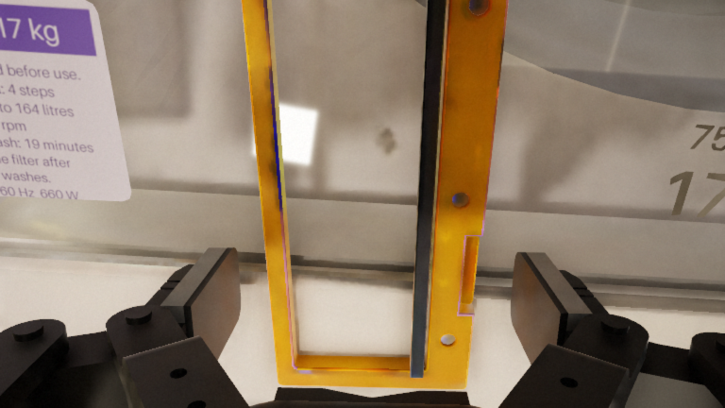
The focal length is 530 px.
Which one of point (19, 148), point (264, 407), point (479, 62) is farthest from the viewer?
point (19, 148)

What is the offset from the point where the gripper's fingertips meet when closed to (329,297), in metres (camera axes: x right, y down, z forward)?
(-0.013, 0.008, 0.009)

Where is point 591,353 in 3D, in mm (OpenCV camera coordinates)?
(40, 26, 94)

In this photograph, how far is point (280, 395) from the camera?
0.282 feet

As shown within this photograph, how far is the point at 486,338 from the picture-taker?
6.54 inches

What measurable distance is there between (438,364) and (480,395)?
0.025m

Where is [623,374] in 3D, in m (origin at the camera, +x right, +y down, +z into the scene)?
(0.039, 0.026, 0.080)

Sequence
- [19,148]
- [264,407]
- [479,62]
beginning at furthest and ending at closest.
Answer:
[19,148] > [479,62] > [264,407]

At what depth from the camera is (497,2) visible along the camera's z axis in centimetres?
11.8

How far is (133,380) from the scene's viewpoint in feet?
0.256

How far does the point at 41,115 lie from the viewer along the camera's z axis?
140 millimetres

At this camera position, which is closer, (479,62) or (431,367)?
(479,62)

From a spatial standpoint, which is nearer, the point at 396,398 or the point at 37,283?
the point at 396,398

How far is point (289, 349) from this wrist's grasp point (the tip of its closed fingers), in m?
0.037

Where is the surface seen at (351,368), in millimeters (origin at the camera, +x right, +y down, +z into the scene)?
(-3, 51, 166)

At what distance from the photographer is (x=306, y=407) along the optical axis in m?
0.082

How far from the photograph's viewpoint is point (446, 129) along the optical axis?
13.1cm

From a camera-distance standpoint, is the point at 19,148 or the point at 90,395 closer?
the point at 90,395

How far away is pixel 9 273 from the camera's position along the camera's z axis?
0.531 ft

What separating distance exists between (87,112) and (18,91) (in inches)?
0.70

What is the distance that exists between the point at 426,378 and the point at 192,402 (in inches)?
4.17

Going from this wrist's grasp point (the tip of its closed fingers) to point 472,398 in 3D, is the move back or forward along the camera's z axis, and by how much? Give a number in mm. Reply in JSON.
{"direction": "forward", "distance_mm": 25}

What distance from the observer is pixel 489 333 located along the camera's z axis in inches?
6.51

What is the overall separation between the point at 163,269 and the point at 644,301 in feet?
0.473

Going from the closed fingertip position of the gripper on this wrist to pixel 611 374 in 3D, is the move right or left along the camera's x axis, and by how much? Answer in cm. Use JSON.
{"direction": "right", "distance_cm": 3.4}

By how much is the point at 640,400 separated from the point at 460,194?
6.2 cm
